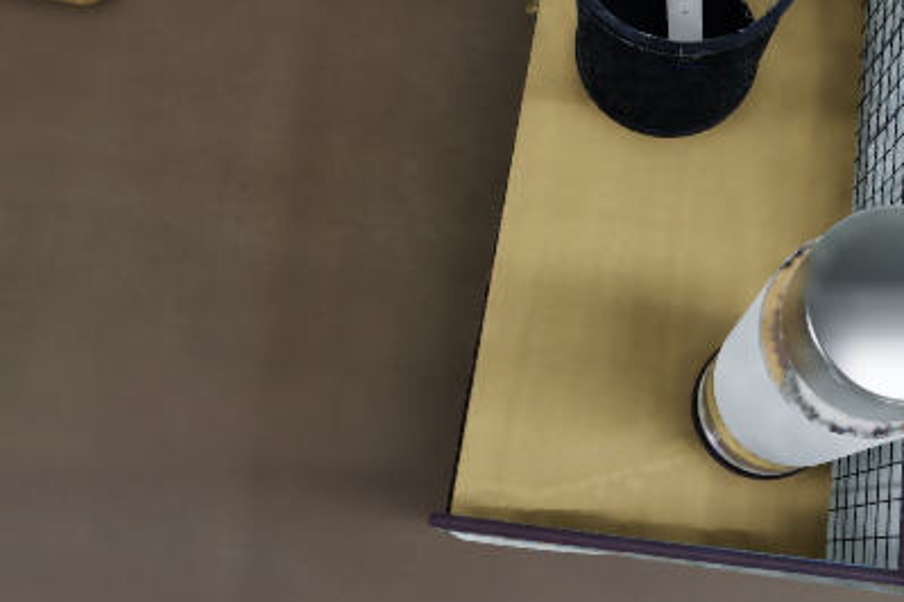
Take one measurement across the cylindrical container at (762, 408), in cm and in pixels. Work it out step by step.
True size: about 5.5 cm
Opposite edges: (785, 260), (903, 436)
Apparent size = sqrt((903 - 785)^2 + (436 - 260)^2) = 212 px
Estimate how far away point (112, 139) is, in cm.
63.8
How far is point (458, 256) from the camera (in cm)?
63.0
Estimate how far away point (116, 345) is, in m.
0.612
